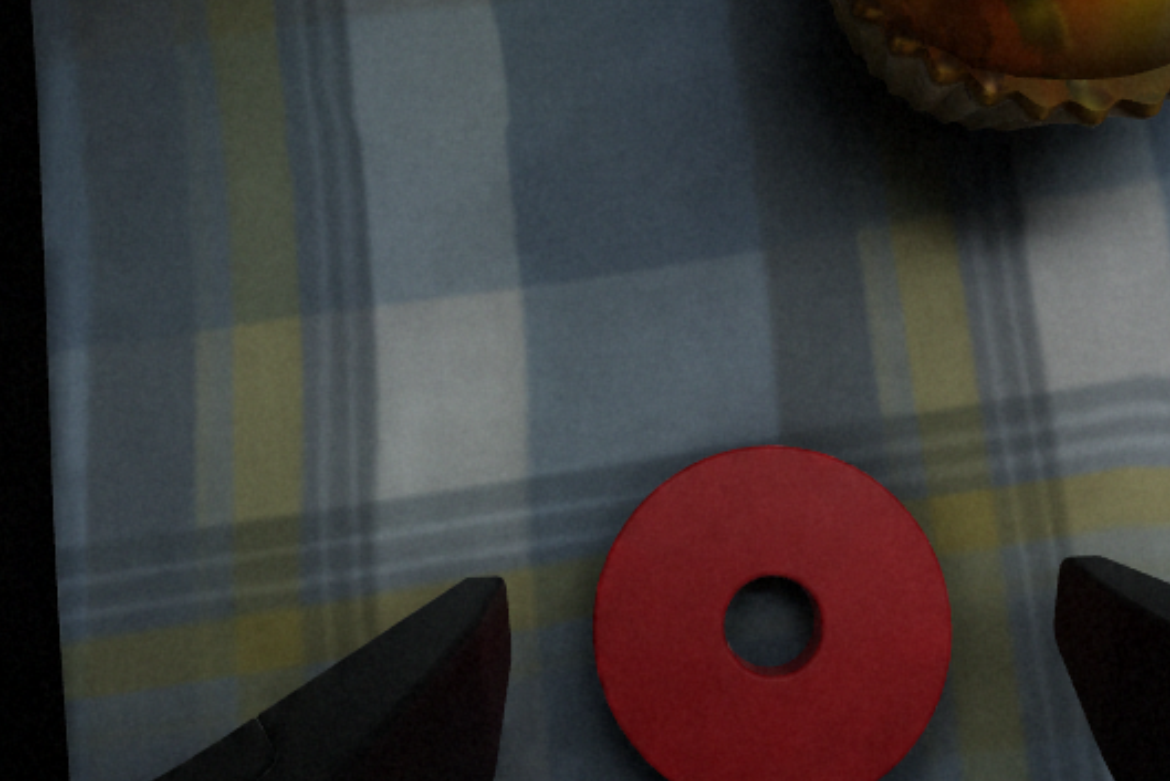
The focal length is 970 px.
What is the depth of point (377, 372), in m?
0.130
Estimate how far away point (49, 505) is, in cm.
68.0
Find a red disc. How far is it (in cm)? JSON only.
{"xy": [671, 700], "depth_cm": 11.7}
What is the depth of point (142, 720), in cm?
12.3
